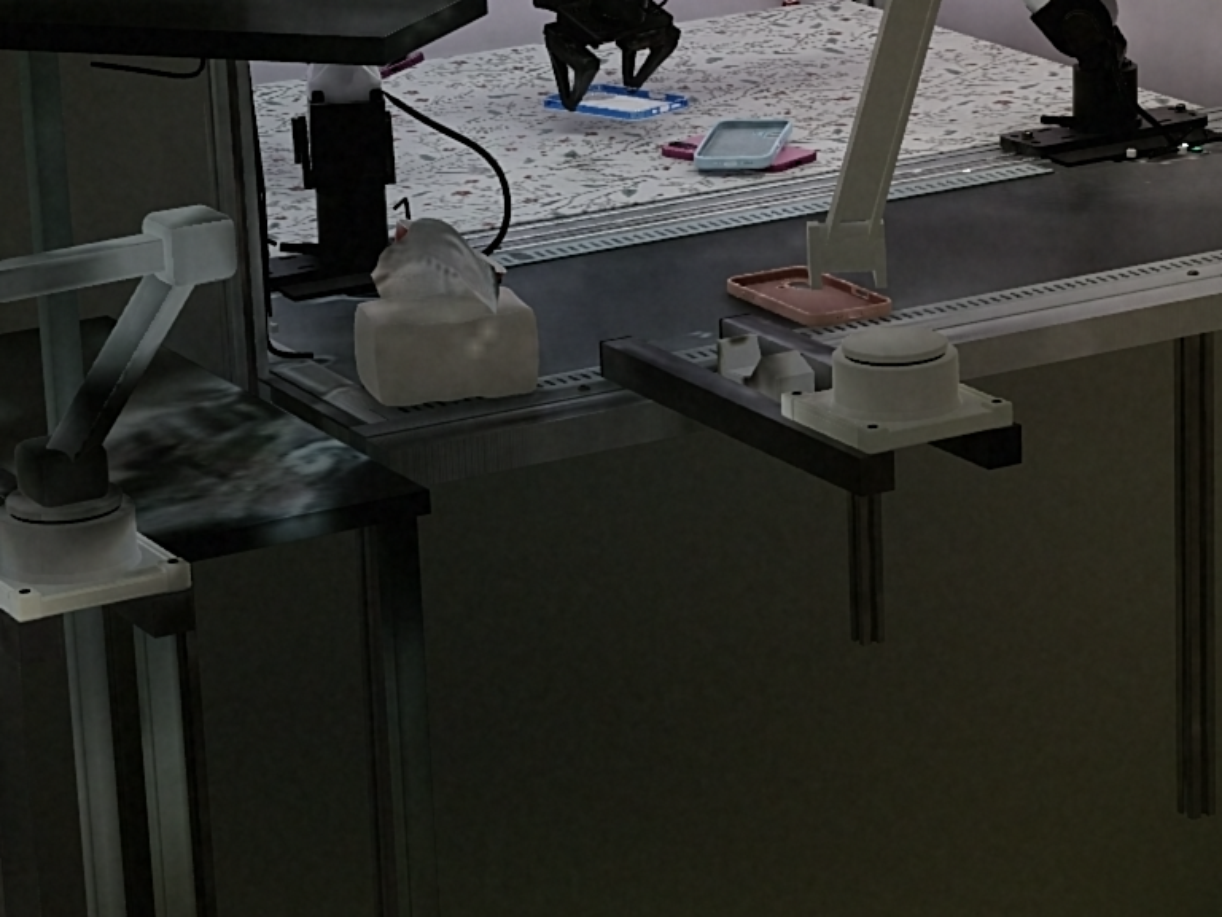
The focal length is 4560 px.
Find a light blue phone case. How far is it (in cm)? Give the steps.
Position in the image: (732, 147)
Edge pixels: (700, 144), (784, 144)
Size in the image = 784 - 700 = 84 px
Physical size ~ 8.1 cm
Distance = focal length * physical size / size in the image = 4560 * 8.1 / 84 = 439.7 cm
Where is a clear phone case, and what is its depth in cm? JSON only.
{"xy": [634, 105], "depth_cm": 450.8}
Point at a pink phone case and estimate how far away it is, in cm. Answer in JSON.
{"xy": [813, 308], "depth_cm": 384.0}
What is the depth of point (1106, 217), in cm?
411.5
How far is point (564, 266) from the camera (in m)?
4.029
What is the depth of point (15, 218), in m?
4.148
